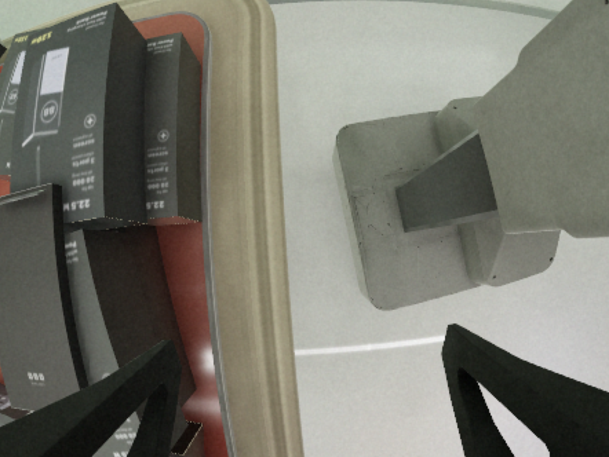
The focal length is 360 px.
The real-world distance between the flat black box at (x=8, y=244) and pixel (x=166, y=123) is approximately 17cm.
Between pixel (x=419, y=125) and pixel (x=569, y=117), the one more in the foreground is pixel (x=569, y=117).
Of the pair the flat black box at (x=8, y=244) and pixel (x=166, y=123), the one farther out is pixel (x=166, y=123).
Pixel (x=536, y=128) appears at a camera distance of 28cm.
Measured in 3D, the distance from pixel (x=465, y=106) to pixel (x=94, y=398) is 92cm.
